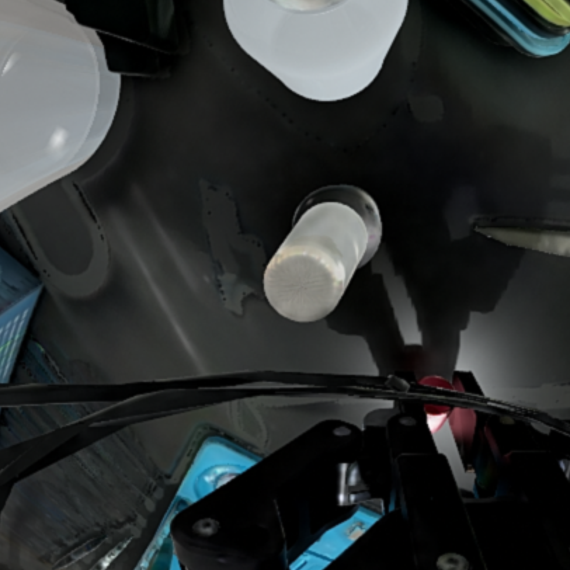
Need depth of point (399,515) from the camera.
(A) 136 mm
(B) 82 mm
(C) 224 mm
B
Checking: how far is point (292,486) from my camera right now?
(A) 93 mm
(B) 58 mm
A
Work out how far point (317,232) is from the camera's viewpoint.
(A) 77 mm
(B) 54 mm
A
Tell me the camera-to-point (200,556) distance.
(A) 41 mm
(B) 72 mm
B
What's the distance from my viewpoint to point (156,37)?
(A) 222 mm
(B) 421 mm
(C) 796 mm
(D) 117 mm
D
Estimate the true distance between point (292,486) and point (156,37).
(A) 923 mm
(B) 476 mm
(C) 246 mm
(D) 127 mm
D
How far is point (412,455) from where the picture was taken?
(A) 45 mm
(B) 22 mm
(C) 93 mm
C
